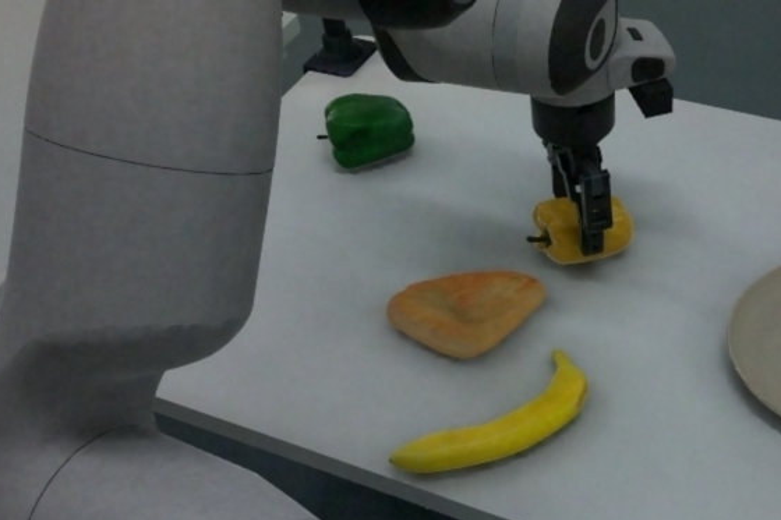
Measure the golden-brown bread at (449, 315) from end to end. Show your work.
Real span ~ 13.4 cm
Opposite edges: (389, 320), (534, 310)
Span in the image = sqrt((534 - 389)**2 + (320 - 310)**2) = 145 px
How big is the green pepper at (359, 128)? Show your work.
Real span ~ 9.8 cm
Opposite edges: (323, 139), (409, 115)
Span in the image = sqrt((409 - 323)**2 + (139 - 115)**2) = 89 px
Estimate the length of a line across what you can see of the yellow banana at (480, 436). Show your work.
Real span ~ 16.4 cm
Opposite edges: (425, 472), (582, 373)
Span in the image = sqrt((582 - 425)**2 + (472 - 373)**2) = 186 px
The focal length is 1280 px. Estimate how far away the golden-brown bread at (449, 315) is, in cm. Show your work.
Depth = focal length * real span / span in the image = 1280 * 13.4 / 145 = 118.3 cm
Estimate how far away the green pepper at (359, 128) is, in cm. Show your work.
Depth = focal length * real span / span in the image = 1280 * 9.8 / 89 = 140.9 cm
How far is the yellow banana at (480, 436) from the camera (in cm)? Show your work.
Depth = focal length * real span / span in the image = 1280 * 16.4 / 186 = 112.9 cm
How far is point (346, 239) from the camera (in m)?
1.30
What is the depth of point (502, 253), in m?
1.26
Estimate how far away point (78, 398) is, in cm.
60.4
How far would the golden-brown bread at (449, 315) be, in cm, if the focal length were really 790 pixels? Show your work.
Depth = focal length * real span / span in the image = 790 * 13.4 / 145 = 73.0 cm
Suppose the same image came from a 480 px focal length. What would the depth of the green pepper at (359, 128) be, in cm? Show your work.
Depth = focal length * real span / span in the image = 480 * 9.8 / 89 = 52.9 cm
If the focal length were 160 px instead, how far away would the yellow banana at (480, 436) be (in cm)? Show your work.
Depth = focal length * real span / span in the image = 160 * 16.4 / 186 = 14.1 cm
